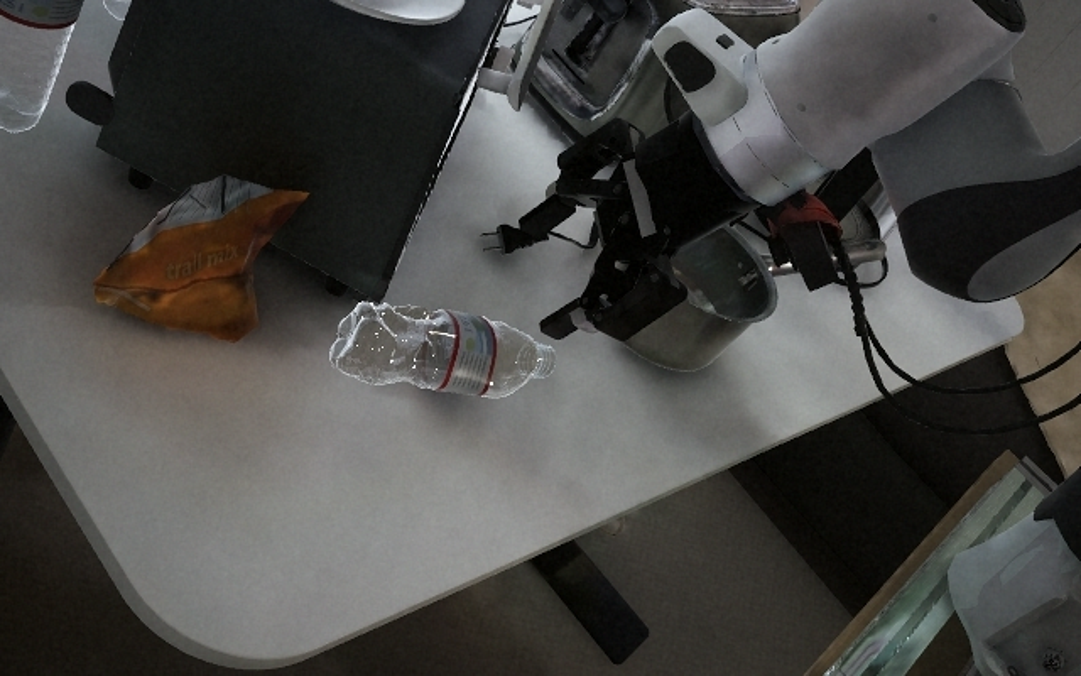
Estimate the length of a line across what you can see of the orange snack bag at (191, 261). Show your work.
Actual size ~ 10.9 cm
Opposite edges: (166, 327), (225, 174)
Size in the image = sqrt((225 - 166)**2 + (327 - 174)**2) = 164 px
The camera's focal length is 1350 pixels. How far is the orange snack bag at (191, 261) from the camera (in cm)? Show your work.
Depth = focal length * actual size / size in the image = 1350 * 10.9 / 164 = 89.7 cm
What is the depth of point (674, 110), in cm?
131.3
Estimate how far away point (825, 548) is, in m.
2.293
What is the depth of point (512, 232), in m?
1.129
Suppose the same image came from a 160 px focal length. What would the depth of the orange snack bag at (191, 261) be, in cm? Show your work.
Depth = focal length * actual size / size in the image = 160 * 10.9 / 164 = 10.6 cm
